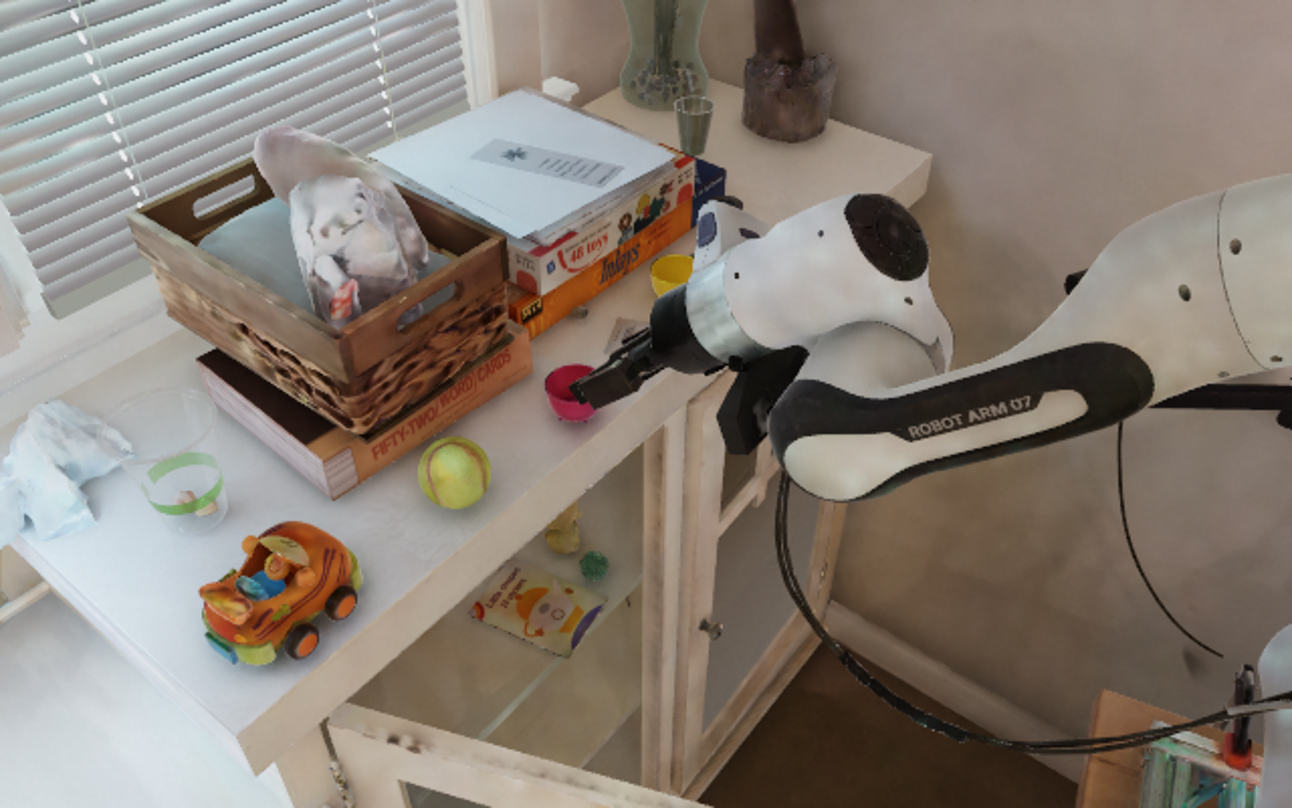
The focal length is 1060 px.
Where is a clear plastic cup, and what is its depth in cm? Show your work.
Pixel: (156, 441)
Edges: (132, 395), (227, 506)
Size in pixels = sqrt((227 - 132)^2 + (506 - 395)^2) = 146 px
Real size: about 12.4 cm
Distance from the camera = focal length * real size / size in pixels = 1060 * 12.4 / 146 = 90.0 cm
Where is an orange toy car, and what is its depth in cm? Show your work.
Pixel: (271, 609)
Edges: (219, 654), (335, 537)
Size in pixels = sqrt((335 - 219)^2 + (654 - 537)^2) = 165 px
Real size: about 12.1 cm
Distance from the camera = focal length * real size / size in pixels = 1060 * 12.1 / 165 = 77.7 cm
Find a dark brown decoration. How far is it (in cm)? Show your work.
Pixel: (788, 79)
Edges: (780, 141), (797, 22)
Size in pixels = sqrt((797 - 780)^2 + (141 - 22)^2) = 120 px
Real size: about 15.5 cm
Distance from the camera = focal length * real size / size in pixels = 1060 * 15.5 / 120 = 136.9 cm
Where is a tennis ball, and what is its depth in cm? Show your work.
Pixel: (443, 473)
Edges: (418, 472), (490, 472)
Size in pixels = 490 - 418 = 72 px
Real size: about 6.2 cm
Distance from the camera = focal length * real size / size in pixels = 1060 * 6.2 / 72 = 91.3 cm
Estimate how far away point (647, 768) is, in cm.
170.3
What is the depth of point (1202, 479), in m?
1.459
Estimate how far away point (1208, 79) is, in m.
1.187
